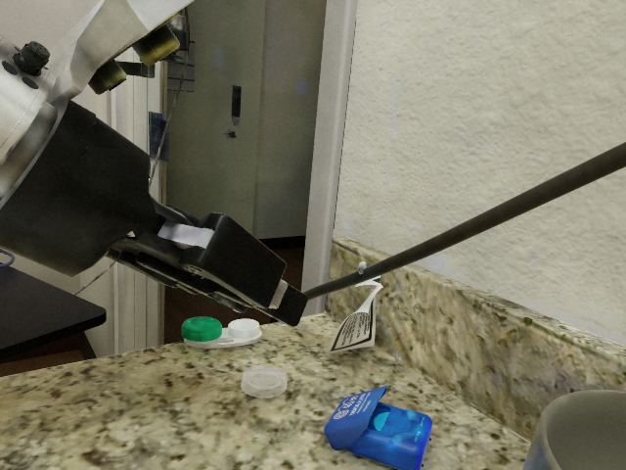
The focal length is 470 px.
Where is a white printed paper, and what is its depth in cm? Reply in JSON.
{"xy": [356, 333], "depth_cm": 37.9}
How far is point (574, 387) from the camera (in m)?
0.27
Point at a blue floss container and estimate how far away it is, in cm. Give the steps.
Pixel: (372, 436)
Edges: (335, 410), (431, 439)
Span in pixels = sqrt((431 - 335)^2 + (439 - 410)^2) = 100 px
Actual span ≈ 5.7 cm
Distance from the camera = focal length * actual span / span in pixels = 470 * 5.7 / 100 = 26.8 cm
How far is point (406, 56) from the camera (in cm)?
38.4
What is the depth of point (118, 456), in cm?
25.5
